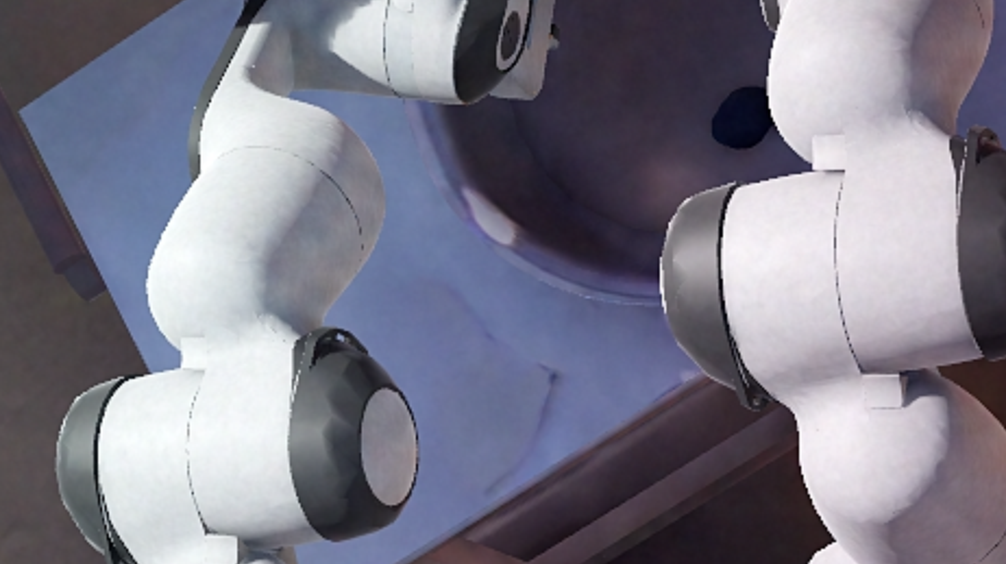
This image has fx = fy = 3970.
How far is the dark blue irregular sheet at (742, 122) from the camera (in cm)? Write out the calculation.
Actual size ≈ 4.3 cm
Endpoints: (742, 87), (742, 147)
Size in pixels = 147 − 87 = 60 px
Distance from the camera = focal length × actual size / size in pixels = 3970 × 4.3 / 60 = 284.5 cm
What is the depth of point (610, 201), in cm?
283.4
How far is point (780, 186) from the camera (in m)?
2.096
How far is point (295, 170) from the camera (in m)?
2.325
